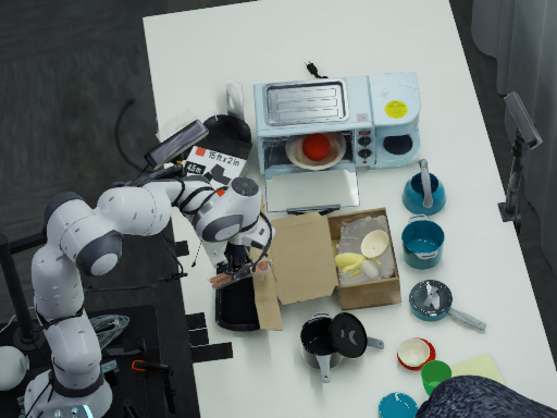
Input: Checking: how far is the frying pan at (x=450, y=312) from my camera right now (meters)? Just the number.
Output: 4.5
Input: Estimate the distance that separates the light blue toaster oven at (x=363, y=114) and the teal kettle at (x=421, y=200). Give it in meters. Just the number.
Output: 0.3
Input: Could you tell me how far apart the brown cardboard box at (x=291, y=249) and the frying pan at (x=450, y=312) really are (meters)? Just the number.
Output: 0.4
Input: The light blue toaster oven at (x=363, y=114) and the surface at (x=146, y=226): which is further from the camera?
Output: light blue toaster oven at (x=363, y=114)
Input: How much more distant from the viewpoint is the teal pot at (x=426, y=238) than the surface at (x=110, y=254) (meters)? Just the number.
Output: 0.8
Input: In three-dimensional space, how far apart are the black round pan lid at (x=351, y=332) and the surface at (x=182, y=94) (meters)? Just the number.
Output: 1.0
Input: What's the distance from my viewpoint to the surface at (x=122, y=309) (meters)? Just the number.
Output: 4.6
